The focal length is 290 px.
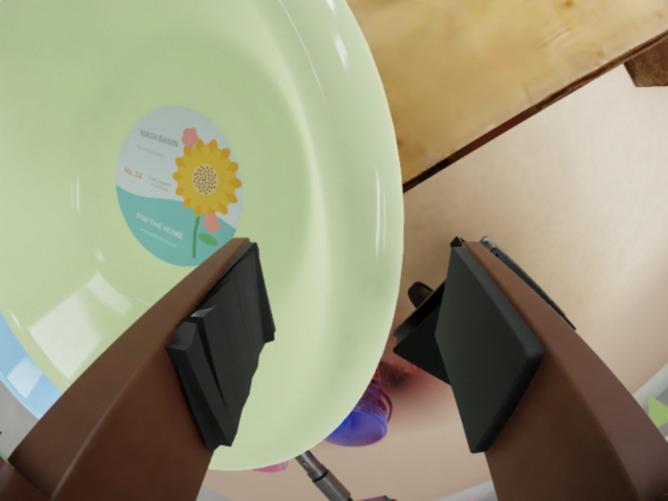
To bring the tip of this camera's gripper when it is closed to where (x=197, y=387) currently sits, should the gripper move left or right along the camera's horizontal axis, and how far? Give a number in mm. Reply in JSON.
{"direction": "left", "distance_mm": 24}

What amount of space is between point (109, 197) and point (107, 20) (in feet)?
0.553

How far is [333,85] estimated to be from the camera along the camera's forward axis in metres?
0.056

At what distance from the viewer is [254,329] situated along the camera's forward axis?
0.061m

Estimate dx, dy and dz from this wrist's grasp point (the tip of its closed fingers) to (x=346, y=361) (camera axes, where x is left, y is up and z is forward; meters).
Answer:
(0.001, -0.023, 0.017)

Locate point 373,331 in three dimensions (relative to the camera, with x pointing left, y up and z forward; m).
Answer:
(-0.011, -0.023, 0.080)

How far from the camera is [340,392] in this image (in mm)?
91

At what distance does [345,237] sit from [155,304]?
4.6cm

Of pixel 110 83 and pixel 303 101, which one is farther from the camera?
pixel 110 83

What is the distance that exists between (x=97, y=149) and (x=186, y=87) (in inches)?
4.71

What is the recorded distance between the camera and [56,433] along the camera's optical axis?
0.61 inches

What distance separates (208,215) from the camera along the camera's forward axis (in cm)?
21.9

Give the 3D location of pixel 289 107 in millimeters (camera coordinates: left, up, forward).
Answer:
(26, 83, 156)

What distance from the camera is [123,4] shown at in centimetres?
10.2

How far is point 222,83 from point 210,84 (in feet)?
0.036

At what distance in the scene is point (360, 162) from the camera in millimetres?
62

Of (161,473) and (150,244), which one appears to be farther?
(150,244)

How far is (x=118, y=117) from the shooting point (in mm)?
195

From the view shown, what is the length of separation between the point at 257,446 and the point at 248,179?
17.4 centimetres

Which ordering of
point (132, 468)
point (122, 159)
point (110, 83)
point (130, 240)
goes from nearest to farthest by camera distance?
point (132, 468) < point (110, 83) < point (122, 159) < point (130, 240)

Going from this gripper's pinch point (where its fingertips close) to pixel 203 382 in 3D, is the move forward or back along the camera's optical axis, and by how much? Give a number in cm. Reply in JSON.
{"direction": "back", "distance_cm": 3.2}

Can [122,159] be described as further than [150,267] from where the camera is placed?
No

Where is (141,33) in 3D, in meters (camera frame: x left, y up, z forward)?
(0.139, 0.157, 0.140)

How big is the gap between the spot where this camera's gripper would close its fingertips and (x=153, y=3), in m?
0.197

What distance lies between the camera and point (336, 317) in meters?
0.083

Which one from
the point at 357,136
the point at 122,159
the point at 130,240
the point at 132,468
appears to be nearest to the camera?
the point at 132,468
